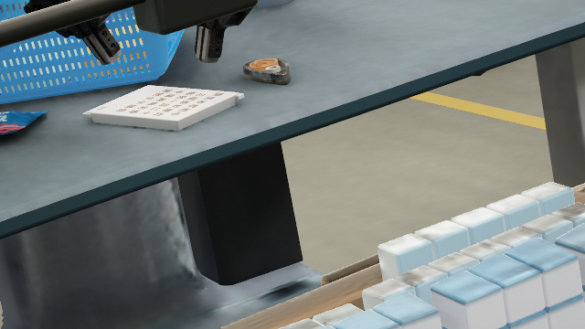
Input: Distance from camera: which is greater, the surface at (280,55) or the surface at (61,206)?
Output: That would be the surface at (280,55).
Input: Find the distance between the white printed packet near (188,104) and the camera.
Output: Somewhere near 7.2 feet.
Input: Find the distance between the surface at (28,186) and the white printed packet near (188,104).
Output: approx 0.7 feet
